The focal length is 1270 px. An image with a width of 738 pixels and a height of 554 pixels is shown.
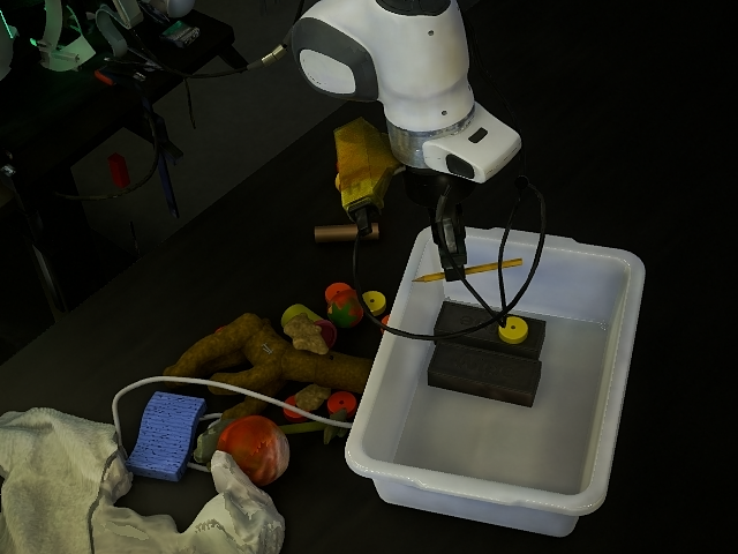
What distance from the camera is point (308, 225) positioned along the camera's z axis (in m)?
1.680

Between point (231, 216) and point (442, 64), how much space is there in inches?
23.92

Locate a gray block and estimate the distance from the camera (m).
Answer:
(494, 374), 1.450 m

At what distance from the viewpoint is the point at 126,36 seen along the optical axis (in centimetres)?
182.7

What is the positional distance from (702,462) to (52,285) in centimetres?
87.8

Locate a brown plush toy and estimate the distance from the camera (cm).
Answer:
(276,366), 146.0 cm

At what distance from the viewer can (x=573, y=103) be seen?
5.944 feet

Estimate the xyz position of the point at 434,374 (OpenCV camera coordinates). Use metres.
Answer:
(0.075, 0.112, 1.458)

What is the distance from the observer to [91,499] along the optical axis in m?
1.374

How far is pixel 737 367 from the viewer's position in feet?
4.827

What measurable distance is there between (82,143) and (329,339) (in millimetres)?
438

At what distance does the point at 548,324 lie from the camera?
5.021ft

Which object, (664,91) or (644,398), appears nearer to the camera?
(644,398)

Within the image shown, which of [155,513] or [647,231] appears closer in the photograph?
[155,513]

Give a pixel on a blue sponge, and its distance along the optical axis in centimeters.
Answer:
[171,418], 145.5 centimeters

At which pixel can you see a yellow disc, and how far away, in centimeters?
[516,331], 147.4 centimeters

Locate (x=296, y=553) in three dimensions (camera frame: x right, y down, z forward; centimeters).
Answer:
(-7.6, 29.2, 134.4)

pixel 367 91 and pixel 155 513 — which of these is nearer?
pixel 367 91

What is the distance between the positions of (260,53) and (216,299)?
5.430 ft

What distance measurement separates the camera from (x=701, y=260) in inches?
62.57

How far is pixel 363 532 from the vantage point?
4.449ft
